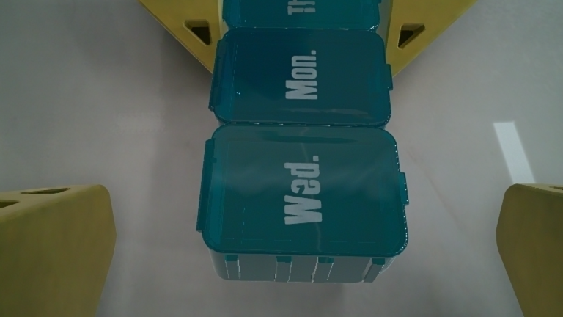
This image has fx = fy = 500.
> Which is nearer to us in this shot, pixel <484, 149> or pixel <227, 304>?
Pixel <227, 304> is the nearer one.
> distance camera the teal pill organizer at <286, 68>
11.4 centimetres from the camera.
> I'd like to know the distance between the teal pill organizer at <286, 68> and pixel <25, 120>.
roughly 7.8 centimetres
> Calculate the distance from pixel <227, 304> to pixel <439, 76>.
Just about 9.0 centimetres.
> How far is pixel <439, 76> from me, looking through this camera?
Close to 15.0 centimetres.
> From the camera's point of view, how much farther is pixel <25, 120> than pixel <301, 84>?
2.9 centimetres, approximately.
> distance from camera to pixel <418, 259>?
Around 12.1 centimetres.
